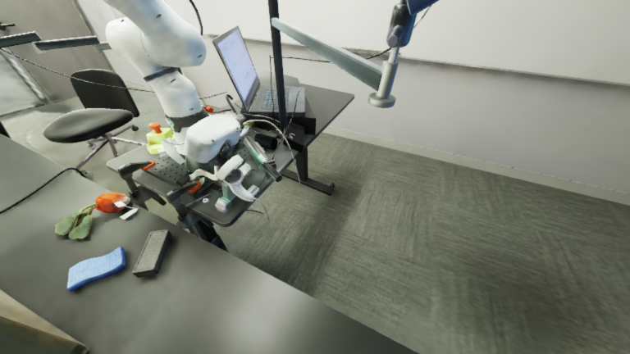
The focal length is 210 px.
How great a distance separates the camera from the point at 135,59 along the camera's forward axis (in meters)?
0.574

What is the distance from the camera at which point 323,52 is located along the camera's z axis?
0.389 meters

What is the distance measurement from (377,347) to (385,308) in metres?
0.826

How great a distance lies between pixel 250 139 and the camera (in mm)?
883

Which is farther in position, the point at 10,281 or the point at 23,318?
the point at 10,281

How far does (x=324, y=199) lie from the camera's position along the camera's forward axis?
176.3cm

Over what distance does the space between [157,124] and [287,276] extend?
102.8 centimetres

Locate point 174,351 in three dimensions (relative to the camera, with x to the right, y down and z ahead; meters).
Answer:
(-0.292, 0.363, 0.441)

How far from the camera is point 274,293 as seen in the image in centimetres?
52.7

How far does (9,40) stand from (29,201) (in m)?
0.516

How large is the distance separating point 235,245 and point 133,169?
872 mm

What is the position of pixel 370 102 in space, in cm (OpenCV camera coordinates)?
(7.2, -9.7, 27.7)

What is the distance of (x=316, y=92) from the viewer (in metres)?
1.435

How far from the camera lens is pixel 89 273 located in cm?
54.5

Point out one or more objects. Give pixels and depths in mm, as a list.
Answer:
- dark grey duster (143, 263): 552 mm
- white vr controller (230, 175): 605 mm
- blue sponge (84, 270): 551 mm

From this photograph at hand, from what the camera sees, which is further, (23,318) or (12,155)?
(12,155)

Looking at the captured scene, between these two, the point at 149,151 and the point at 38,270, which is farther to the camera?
the point at 149,151

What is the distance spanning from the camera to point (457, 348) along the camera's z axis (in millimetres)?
1024
